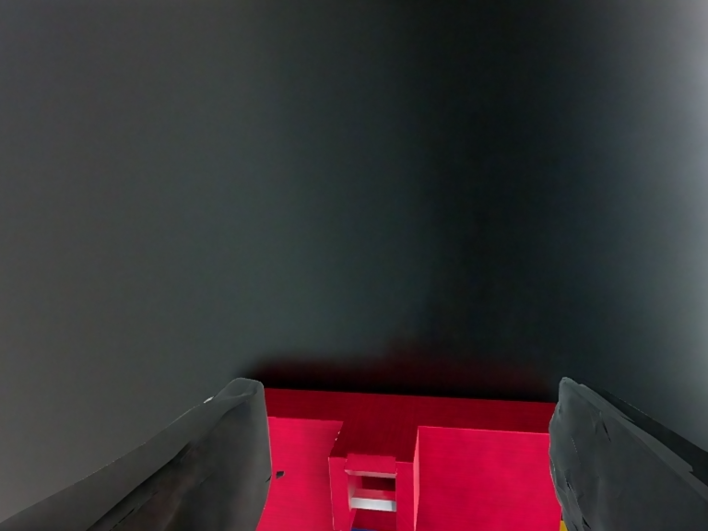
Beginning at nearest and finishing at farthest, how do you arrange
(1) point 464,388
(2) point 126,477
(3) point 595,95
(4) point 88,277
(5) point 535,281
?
(2) point 126,477 → (3) point 595,95 → (5) point 535,281 → (1) point 464,388 → (4) point 88,277

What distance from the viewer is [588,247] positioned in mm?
193

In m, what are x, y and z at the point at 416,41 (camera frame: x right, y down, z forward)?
(0.028, -0.100, 0.190)

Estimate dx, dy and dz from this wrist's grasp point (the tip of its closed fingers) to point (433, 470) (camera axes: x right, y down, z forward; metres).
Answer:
(0.027, 0.068, 0.122)

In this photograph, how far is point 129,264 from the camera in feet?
0.825

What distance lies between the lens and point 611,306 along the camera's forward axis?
0.197 metres

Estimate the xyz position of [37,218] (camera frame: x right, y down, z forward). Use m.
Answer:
(-0.172, -0.026, 0.258)

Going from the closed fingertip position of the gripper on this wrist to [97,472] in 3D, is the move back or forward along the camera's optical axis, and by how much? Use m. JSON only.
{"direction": "back", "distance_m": 0.029}

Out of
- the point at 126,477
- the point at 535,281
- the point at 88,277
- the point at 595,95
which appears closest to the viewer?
the point at 126,477

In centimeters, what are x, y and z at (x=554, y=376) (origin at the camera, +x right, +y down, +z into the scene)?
(10.3, 5.7, 21.1)

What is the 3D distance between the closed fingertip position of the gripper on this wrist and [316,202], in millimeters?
153

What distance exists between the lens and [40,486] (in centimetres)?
31.0

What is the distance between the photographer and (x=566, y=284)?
0.199 meters

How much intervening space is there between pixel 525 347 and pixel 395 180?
0.349ft

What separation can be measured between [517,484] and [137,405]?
0.725 feet

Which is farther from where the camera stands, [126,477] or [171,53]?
[171,53]

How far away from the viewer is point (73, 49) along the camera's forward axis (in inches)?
8.98

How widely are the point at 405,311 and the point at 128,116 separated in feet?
0.559

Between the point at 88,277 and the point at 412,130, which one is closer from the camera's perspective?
the point at 412,130

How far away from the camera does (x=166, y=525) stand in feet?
0.176

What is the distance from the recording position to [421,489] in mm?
207

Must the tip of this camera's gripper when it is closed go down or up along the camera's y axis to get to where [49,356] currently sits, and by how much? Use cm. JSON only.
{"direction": "down", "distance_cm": 2.5}

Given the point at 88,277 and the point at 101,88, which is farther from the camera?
the point at 88,277

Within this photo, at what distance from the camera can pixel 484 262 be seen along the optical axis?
0.206 m

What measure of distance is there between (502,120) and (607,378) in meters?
0.137

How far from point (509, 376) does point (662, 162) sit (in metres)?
0.123

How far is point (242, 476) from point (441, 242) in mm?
157
